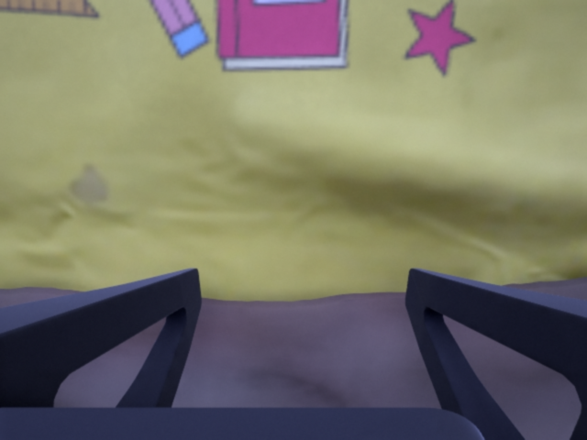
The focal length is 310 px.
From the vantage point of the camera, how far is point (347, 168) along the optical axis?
0.132 m

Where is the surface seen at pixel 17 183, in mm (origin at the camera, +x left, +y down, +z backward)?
(117, -15, -132)

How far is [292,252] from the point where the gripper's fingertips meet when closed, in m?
0.035

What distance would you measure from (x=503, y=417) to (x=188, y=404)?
12.5 centimetres

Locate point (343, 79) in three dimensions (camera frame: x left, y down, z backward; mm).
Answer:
(-21, -58, -128)

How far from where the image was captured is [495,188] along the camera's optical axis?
0.135 metres

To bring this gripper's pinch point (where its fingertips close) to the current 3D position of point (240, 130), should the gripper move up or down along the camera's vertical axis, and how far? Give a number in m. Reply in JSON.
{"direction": "up", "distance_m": 0.060}

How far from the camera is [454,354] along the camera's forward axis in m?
0.084

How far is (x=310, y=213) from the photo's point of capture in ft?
0.447

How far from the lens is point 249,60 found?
0.125 metres

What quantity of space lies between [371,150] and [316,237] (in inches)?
1.74

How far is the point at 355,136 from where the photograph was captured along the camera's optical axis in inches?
5.11

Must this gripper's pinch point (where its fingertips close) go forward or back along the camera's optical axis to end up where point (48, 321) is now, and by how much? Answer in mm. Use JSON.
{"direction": "back", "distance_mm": 63}

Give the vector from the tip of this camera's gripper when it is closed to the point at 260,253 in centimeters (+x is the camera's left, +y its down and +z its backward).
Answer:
(1.8, -0.7, -3.4)

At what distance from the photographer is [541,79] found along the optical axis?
13.2cm

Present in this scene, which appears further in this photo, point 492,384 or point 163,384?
point 492,384

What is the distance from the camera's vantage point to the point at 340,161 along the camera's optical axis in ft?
0.430

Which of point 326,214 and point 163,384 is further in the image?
point 326,214

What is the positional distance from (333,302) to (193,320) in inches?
2.50

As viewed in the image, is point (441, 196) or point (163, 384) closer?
point (163, 384)

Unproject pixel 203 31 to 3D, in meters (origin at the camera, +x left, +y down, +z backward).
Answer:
(0.036, -0.075, -0.123)

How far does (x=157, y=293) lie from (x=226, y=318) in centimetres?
7.0

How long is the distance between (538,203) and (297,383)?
0.134 metres

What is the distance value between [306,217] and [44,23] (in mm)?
129

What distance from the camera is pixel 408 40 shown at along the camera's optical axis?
12.7 centimetres
